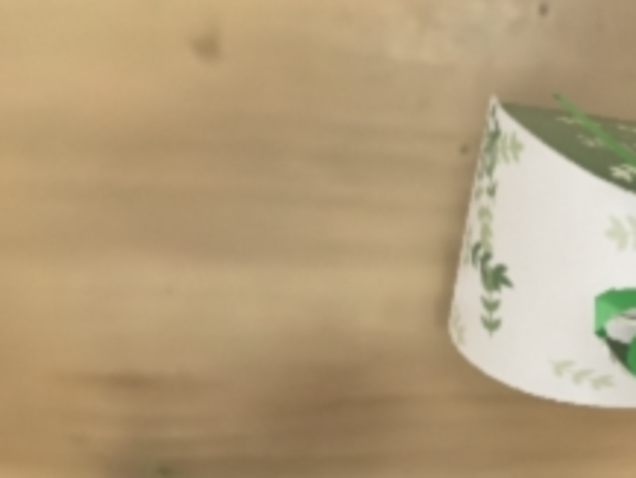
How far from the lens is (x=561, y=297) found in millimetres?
156

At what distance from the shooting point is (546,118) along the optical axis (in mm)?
181

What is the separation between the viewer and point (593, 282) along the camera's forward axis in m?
0.148

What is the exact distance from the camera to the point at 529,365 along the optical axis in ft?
0.552

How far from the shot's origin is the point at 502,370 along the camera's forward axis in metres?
0.177

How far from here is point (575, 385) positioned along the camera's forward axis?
0.160 meters

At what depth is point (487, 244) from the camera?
0.181m
